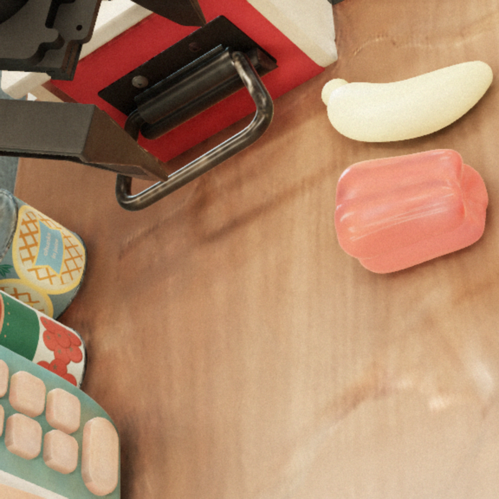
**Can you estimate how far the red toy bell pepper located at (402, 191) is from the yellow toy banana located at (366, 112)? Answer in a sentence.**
The 3D distance between the yellow toy banana located at (366, 112) and the red toy bell pepper located at (402, 191) comes to 7.1 centimetres.

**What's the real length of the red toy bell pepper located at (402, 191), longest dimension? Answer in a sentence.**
At its longest, the red toy bell pepper located at (402, 191) measures roughly 6.6 centimetres.

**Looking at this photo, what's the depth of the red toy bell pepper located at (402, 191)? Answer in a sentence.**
The camera is separated from the red toy bell pepper located at (402, 191) by 51.5 centimetres.

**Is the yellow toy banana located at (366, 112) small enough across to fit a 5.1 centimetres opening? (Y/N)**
Y

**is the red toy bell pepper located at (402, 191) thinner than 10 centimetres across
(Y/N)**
Y

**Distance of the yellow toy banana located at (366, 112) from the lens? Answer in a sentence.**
Measured from the camera, the yellow toy banana located at (366, 112) is 57.2 centimetres away.

